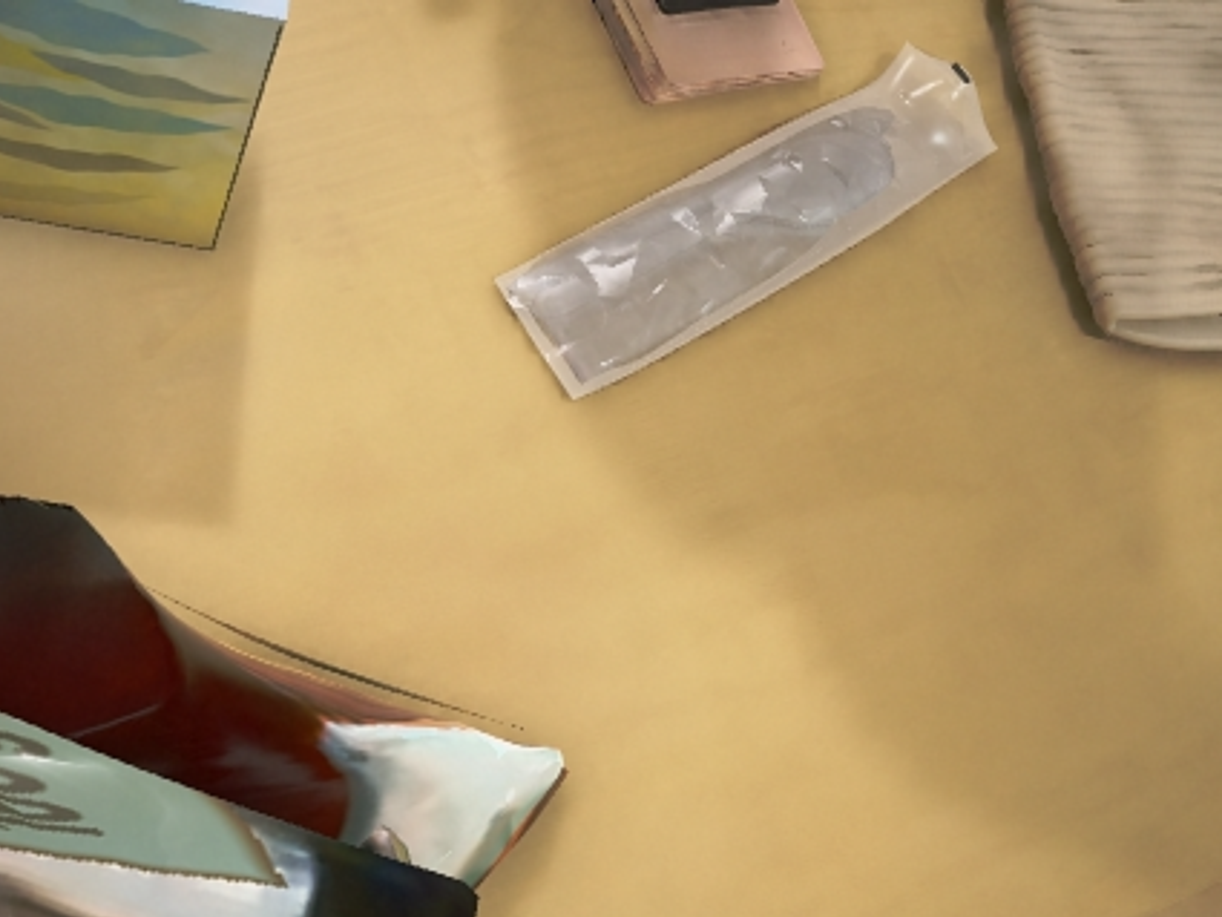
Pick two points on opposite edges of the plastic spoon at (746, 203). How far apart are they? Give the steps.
Actual size: about 5.0 cm
Edges: (720, 158), (792, 281)
Size in pixels = sqrt((792 - 720)^2 + (281 - 158)^2) = 143 px
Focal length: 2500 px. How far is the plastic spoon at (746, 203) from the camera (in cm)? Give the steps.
Depth = focal length * actual size / size in pixels = 2500 * 5.0 / 143 = 87.4 cm
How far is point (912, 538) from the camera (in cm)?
83.5
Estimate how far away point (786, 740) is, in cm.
78.8
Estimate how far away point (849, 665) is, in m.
0.807
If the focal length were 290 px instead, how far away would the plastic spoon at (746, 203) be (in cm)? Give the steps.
Depth = focal length * actual size / size in pixels = 290 * 5.0 / 143 = 10.1 cm
